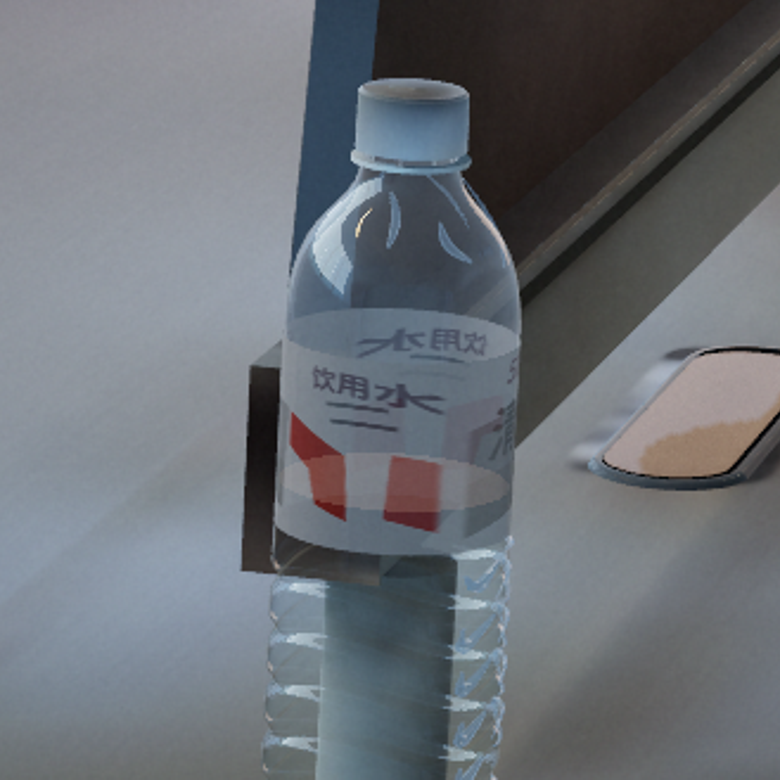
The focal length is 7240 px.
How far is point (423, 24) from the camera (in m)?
2.096
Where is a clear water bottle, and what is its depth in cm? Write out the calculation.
Location: (390, 555)
Edge pixels: (277, 470), (511, 483)
Apparent size = sqrt((511 - 277)^2 + (483 - 470)^2) = 234 px
Actual size ≈ 6.4 cm
Depth = focal length * actual size / apparent size = 7240 * 6.4 / 234 = 198.0 cm
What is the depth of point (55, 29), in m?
3.158
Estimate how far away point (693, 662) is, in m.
2.226
